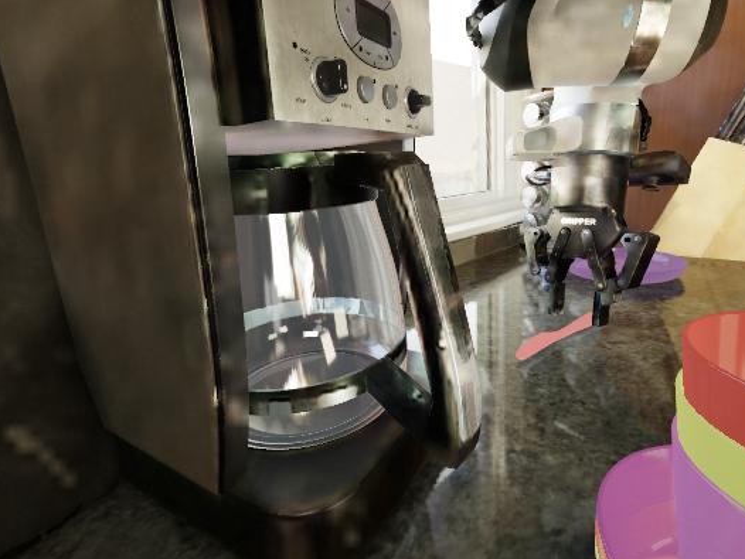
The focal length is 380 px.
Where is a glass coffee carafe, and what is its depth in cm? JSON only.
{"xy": [300, 351], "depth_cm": 21.3}
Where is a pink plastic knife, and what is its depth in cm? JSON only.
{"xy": [534, 343], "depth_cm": 41.7}
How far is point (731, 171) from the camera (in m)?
0.64
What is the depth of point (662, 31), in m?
0.29
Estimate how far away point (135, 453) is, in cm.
25.9
